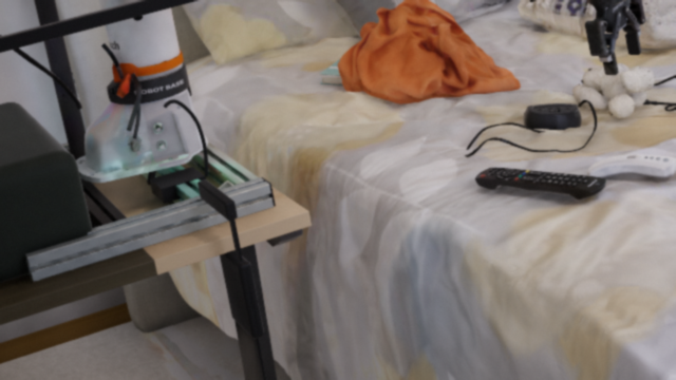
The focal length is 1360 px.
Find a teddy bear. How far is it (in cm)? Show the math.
Location: (597, 82)
Endpoints: (584, 73), (646, 98)
Apparent span = sqrt((646 - 584)^2 + (98 - 73)^2) = 67 px
True span ≈ 12.4 cm
Depth = focal length * true span / apparent span = 1360 * 12.4 / 67 = 251.7 cm
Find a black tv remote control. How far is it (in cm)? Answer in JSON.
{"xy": [531, 182], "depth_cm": 207.4}
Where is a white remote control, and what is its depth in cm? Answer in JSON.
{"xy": [607, 169], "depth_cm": 209.5}
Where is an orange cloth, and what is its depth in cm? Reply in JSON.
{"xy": [433, 43], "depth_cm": 265.4}
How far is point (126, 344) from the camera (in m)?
3.409
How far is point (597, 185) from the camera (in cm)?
202.3
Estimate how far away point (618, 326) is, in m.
1.699
